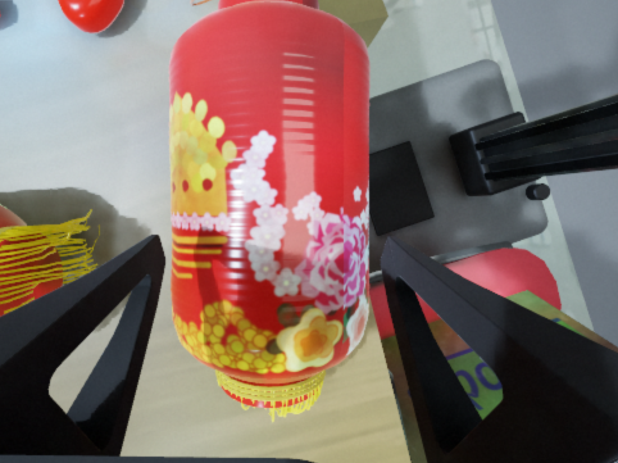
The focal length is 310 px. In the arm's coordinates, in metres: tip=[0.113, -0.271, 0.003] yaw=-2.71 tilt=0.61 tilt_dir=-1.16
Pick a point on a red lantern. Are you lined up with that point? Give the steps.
Red lantern: at (259, 239)
Going straight down, the gripper lands at: (272, 245)
Gap right in the picture ≈ -0.005 m
Gap up in the picture ≈ 0.003 m
Picture right, in the arm's axes = (cos(yaw), sin(yaw)) = (cos(-2.71), sin(-2.71)) = (-0.908, -0.418)
Picture up, in the arm's axes = (-sin(yaw), cos(yaw)) = (0.418, -0.908)
Move = gap right * picture right + gap up * picture up = -0.005 * (-0.908, -0.418) + 0.003 * (0.418, -0.908) = (0.006, -0.001) m
New position = tip + move = (0.113, -0.271) + (0.006, -0.001) = (0.119, -0.272) m
Length of the move = sqrt(0.006^2 + (-0.001)^2) = 0.006 m
Lined up (within 0.02 m)? 0.006 < 0.02, so yes
